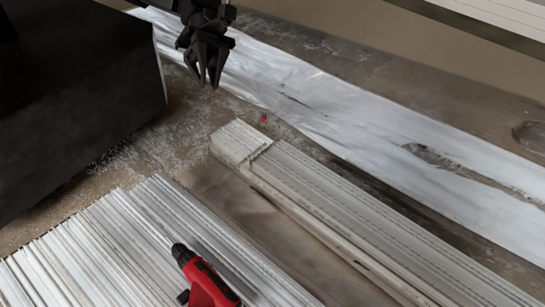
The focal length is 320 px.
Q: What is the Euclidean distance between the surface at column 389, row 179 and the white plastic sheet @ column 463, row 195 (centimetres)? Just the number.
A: 19.1
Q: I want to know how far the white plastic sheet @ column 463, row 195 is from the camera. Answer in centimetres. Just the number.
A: 83.3
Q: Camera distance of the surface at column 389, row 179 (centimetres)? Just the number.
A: 84.6
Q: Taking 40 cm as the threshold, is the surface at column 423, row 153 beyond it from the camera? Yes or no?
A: Yes
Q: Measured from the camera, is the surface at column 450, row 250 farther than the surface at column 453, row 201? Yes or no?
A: No
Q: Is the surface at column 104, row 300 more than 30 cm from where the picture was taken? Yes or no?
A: Yes
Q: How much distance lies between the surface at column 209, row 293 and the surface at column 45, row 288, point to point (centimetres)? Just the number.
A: 29.9
